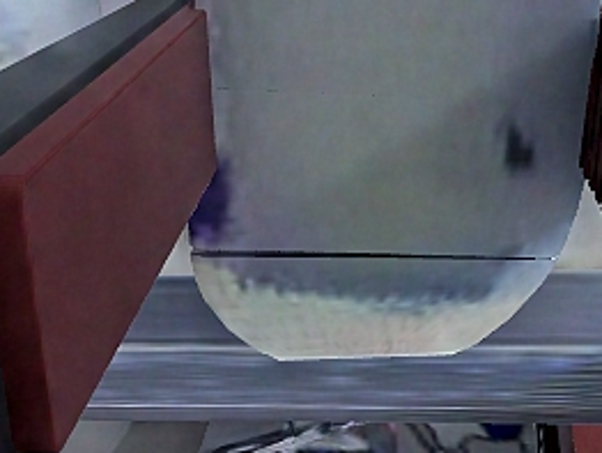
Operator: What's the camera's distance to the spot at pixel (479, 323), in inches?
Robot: 5.1
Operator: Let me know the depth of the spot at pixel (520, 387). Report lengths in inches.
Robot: 6.2
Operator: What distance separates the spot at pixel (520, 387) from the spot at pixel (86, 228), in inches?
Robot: 4.3
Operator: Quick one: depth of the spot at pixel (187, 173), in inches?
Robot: 4.0
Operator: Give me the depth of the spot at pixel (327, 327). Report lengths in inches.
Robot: 5.1
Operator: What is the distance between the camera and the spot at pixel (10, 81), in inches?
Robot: 3.0
